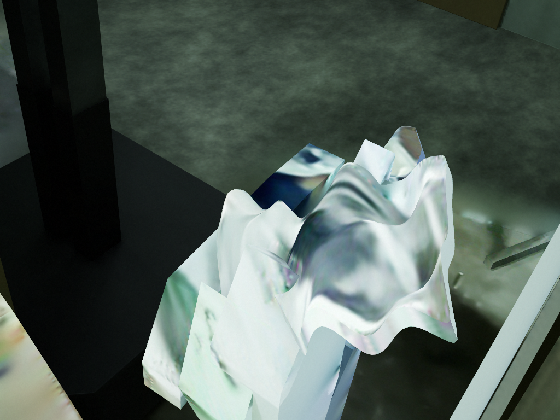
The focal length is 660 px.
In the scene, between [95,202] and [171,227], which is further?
[171,227]

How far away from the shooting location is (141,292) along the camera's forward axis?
128.9 centimetres

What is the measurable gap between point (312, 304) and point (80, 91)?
991 mm

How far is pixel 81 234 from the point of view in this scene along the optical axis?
1303 millimetres

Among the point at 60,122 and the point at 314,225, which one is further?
the point at 60,122

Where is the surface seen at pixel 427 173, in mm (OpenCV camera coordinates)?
(47, -12, 211)

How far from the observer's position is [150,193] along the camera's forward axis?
150.3 centimetres

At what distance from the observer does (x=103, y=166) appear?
1.227 metres

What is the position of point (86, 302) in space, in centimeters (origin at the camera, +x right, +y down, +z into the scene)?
(-36.7, 17.5, 125.9)

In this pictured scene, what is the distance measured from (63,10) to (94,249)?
0.506 meters

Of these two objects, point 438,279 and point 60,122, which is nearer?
point 438,279

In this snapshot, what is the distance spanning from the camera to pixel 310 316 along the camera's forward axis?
188 mm

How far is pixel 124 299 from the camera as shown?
1273 mm

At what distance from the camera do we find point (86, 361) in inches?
45.77

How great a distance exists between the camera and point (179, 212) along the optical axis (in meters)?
1.467

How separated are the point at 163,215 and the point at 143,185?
0.113 meters

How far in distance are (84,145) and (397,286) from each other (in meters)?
1.046
